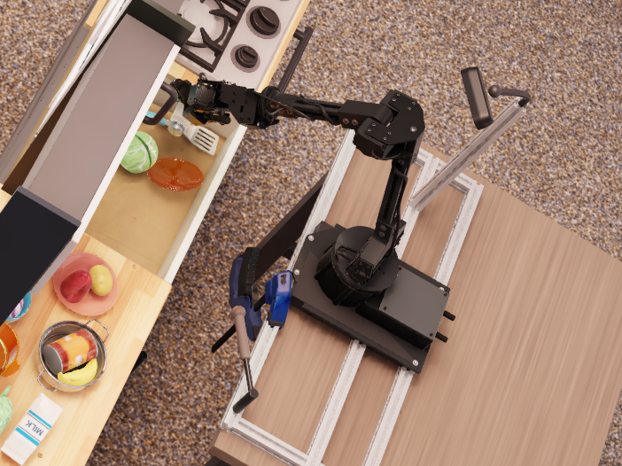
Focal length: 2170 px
the silver metal pot seen at (56, 330) z distance from camera (m) = 2.96
line length the orange can seen at (78, 351) to pixel (96, 283) (m) = 0.12
the silver metal pot seen at (56, 330) to the dark red toy seen at (73, 283) dist (m) = 0.07
